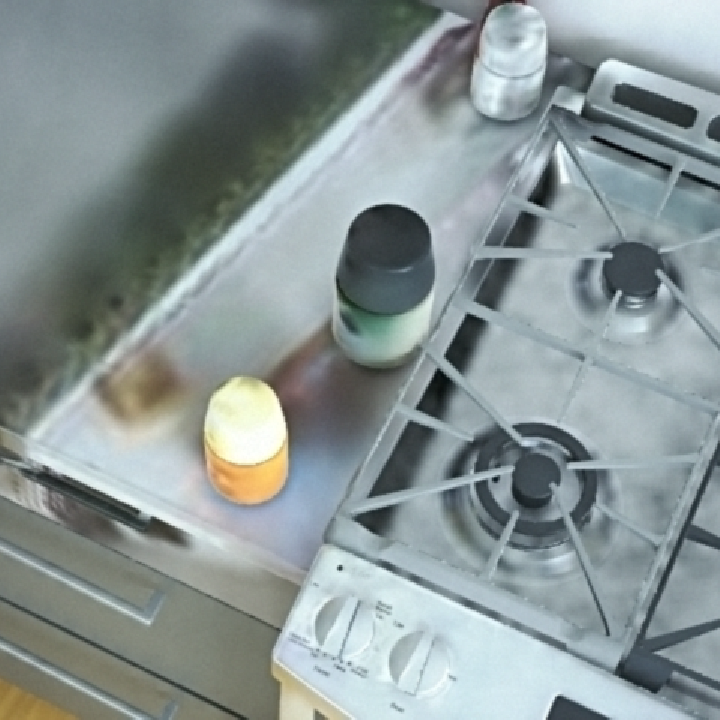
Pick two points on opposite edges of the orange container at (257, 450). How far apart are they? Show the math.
True size ≈ 7.2 cm
Edge pixels: (204, 440), (287, 440)
Size in the image = 287 - 204 = 83 px
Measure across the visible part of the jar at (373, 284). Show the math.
True size ≈ 8.8 cm
Edge pixels: (336, 282), (434, 289)
Size in the image = √((434 - 336)² + (289 - 282)²) = 98 px
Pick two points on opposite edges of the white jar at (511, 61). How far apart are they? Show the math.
True size ≈ 7.2 cm
Edge pixels: (474, 56), (545, 66)
Size in the image = √((545 - 474)² + (66 - 56)²) = 72 px
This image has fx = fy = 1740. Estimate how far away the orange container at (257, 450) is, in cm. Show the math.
Depth = focal length × true size / size in the image = 1740 × 7.2 / 83 = 150.9 cm
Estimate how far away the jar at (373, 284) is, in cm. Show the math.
Depth = focal length × true size / size in the image = 1740 × 8.8 / 98 = 156.2 cm
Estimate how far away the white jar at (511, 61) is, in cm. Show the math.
Depth = focal length × true size / size in the image = 1740 × 7.2 / 72 = 174.0 cm
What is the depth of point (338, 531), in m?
1.51
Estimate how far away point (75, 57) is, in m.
1.81
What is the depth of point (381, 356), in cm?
160.3
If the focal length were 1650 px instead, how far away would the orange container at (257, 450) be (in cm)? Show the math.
Depth = focal length × true size / size in the image = 1650 × 7.2 / 83 = 143.1 cm
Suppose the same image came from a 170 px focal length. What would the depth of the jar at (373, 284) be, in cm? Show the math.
Depth = focal length × true size / size in the image = 170 × 8.8 / 98 = 15.3 cm
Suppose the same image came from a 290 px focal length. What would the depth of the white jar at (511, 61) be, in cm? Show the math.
Depth = focal length × true size / size in the image = 290 × 7.2 / 72 = 29.0 cm
